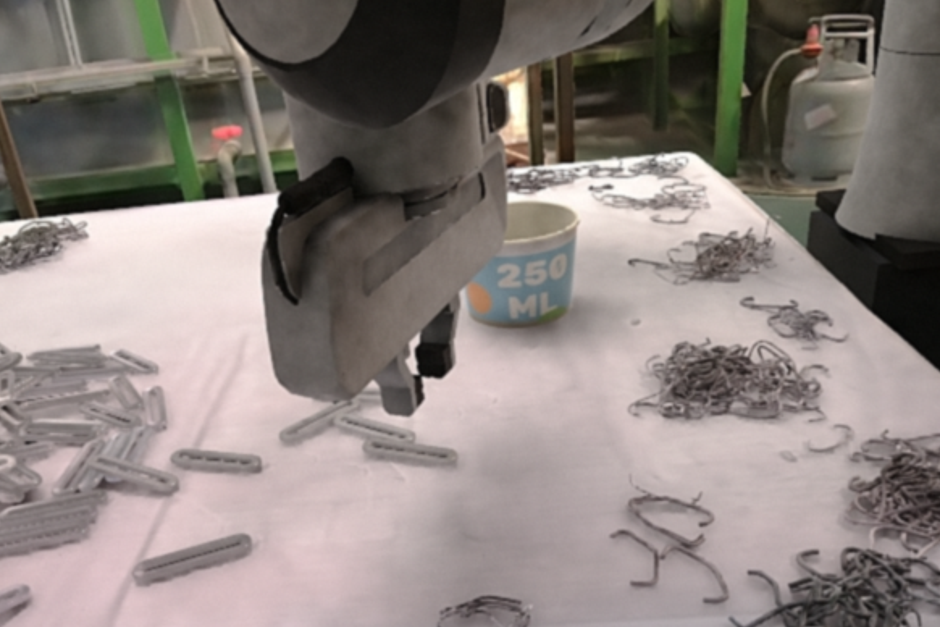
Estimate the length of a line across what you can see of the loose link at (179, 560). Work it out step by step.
Actual size ≈ 5.9 cm
Edge pixels: (132, 574), (251, 540)
Size in the image = √((251 − 132)² + (574 − 540)²) = 124 px
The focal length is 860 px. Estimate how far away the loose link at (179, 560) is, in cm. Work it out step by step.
Depth = focal length × actual size / size in the image = 860 × 5.9 / 124 = 40.9 cm
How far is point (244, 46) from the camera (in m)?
0.25
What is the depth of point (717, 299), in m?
0.64
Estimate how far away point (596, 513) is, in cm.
43.4
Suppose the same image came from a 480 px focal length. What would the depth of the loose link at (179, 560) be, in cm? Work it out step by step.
Depth = focal length × actual size / size in the image = 480 × 5.9 / 124 = 22.8 cm
